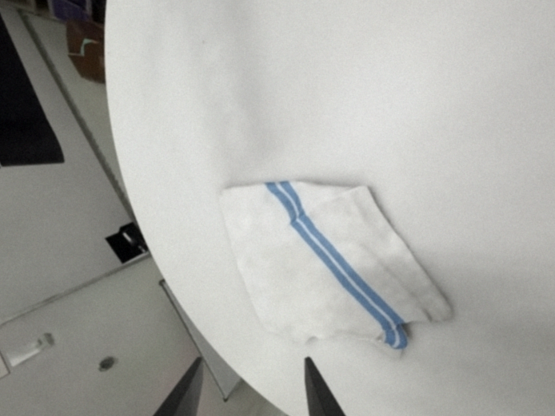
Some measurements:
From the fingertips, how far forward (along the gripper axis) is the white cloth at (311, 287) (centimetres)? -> 13.7cm.
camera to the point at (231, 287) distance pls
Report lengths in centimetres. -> 38.0cm.
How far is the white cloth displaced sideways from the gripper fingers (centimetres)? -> Right 6.2cm.
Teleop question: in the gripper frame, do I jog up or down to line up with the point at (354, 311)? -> Down.
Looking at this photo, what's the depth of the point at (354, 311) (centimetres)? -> 19.5cm.
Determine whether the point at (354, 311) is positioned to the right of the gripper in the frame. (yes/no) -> Yes.
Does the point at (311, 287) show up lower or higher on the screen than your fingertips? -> Higher.
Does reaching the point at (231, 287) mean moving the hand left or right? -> Left.
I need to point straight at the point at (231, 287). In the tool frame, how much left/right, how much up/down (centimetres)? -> Left 6.2cm, down 6.3cm.
